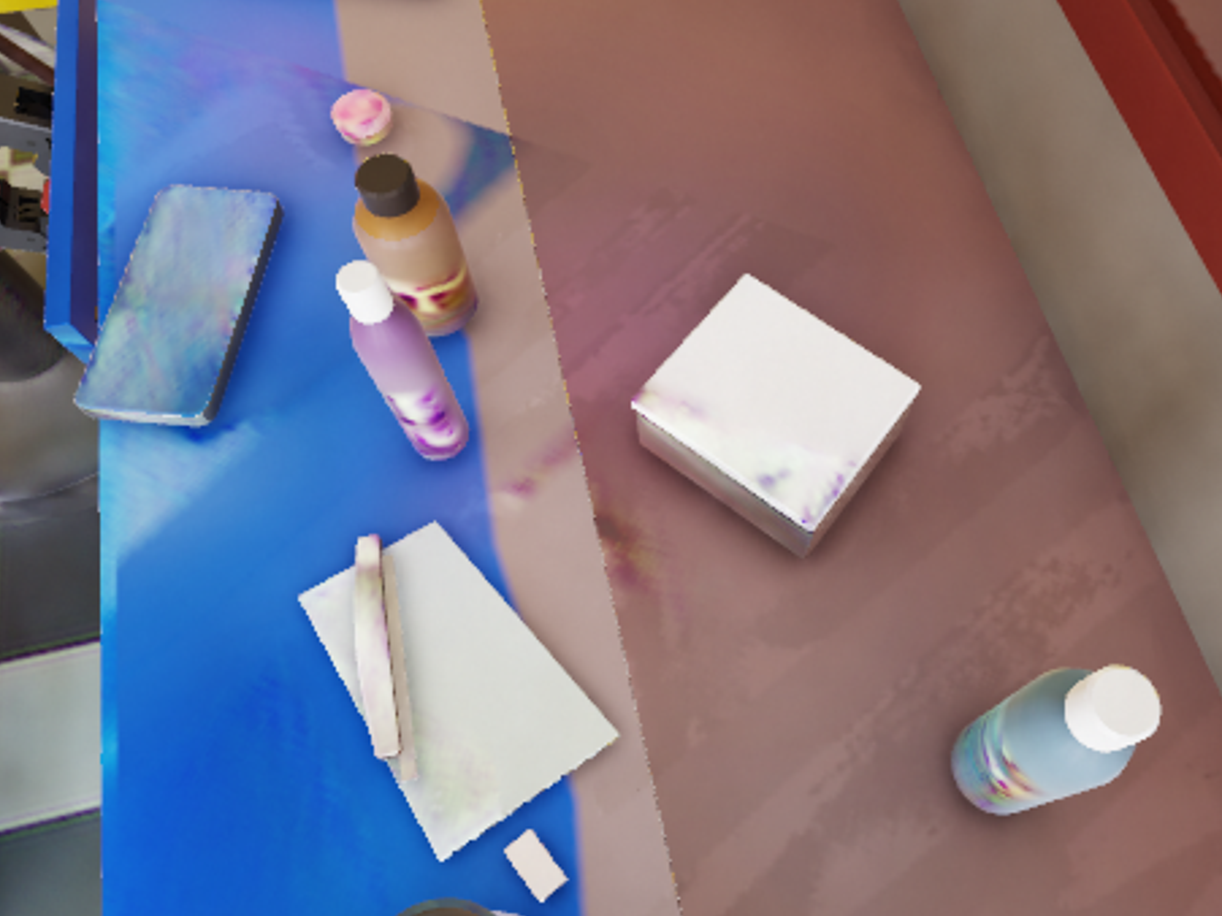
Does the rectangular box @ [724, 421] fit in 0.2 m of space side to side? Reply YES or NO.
YES
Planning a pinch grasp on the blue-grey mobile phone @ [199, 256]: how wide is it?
0.079 m
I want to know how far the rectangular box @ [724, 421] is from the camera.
0.519 m
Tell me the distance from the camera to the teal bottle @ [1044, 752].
0.382 m
